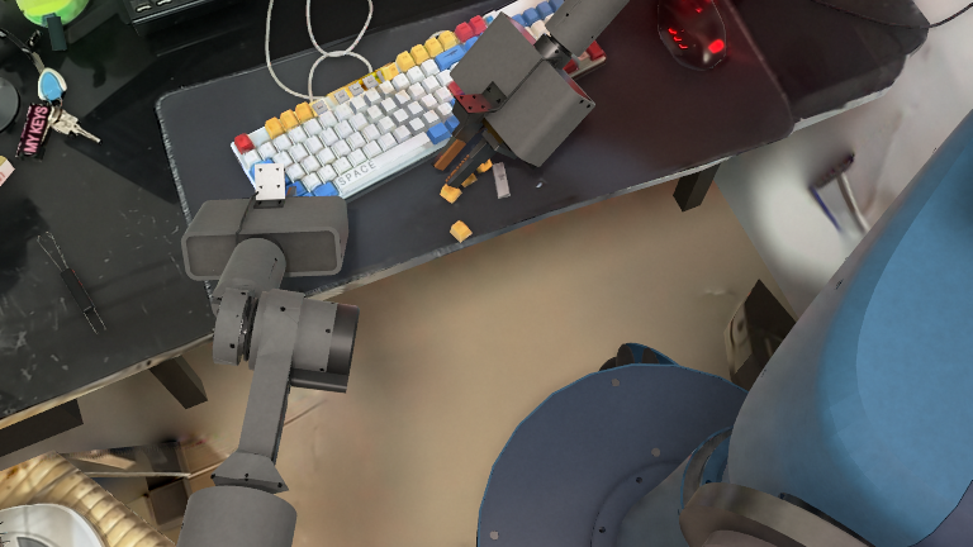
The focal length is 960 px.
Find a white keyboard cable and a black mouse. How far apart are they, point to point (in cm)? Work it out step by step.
White keyboard cable: pixel (370, 69), depth ≈ 109.6 cm
Black mouse: pixel (680, 27), depth ≈ 110.6 cm
Offset in the image plane ≈ 36.0 cm
Depth offset = 110.6 - 109.6 = 1.0 cm
Straight-line distance = √(offset in the image plane² + depth offset²) = √(36.0² + 1.0²) = 36.0 cm
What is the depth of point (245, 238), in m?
0.839
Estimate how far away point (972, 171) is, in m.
0.477
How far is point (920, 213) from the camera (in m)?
0.466
